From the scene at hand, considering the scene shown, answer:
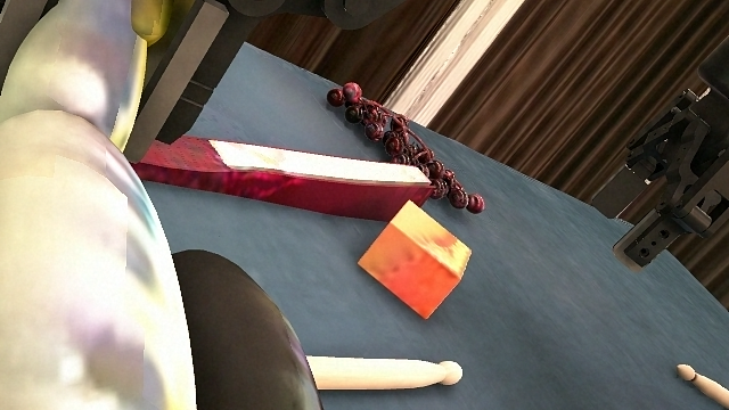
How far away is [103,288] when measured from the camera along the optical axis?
0.09 meters

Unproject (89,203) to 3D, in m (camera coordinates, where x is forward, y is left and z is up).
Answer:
(0.092, 0.034, 0.000)

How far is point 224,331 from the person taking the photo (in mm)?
146

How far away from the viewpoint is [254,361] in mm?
143

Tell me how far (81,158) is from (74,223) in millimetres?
12

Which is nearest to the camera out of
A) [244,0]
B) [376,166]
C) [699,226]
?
[244,0]

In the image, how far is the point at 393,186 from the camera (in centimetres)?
53.6

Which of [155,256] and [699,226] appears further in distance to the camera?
[699,226]

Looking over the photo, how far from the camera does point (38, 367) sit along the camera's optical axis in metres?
0.08

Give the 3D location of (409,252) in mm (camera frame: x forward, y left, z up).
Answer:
(467, -28, -29)

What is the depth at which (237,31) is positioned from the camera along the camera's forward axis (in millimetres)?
143

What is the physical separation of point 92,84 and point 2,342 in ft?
0.19

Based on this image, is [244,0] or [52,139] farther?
[244,0]

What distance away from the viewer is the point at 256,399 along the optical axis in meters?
0.14

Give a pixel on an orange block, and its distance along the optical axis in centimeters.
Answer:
(420, 255), 46.6 centimeters

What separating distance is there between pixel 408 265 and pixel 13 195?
390 mm

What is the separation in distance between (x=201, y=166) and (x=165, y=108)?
28.4 cm

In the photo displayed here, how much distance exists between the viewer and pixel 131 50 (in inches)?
5.12
